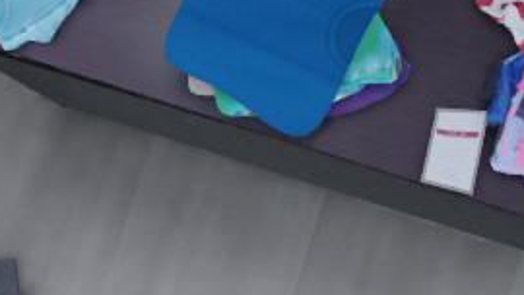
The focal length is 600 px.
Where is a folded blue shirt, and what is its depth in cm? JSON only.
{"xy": [235, 6], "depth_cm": 94.2}
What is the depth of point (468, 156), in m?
0.952
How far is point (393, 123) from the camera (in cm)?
99.0
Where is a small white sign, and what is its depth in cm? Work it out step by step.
Position in the image: (455, 173)
Edge pixels: (446, 187), (462, 108)
Size in pixels = √((462 − 446)² + (187 − 108)²) = 81 px
Real size ≈ 13.3 cm
Distance = focal length × real size ÷ size in pixels = 600 × 13.3 ÷ 81 = 98.5 cm
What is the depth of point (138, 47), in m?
1.091
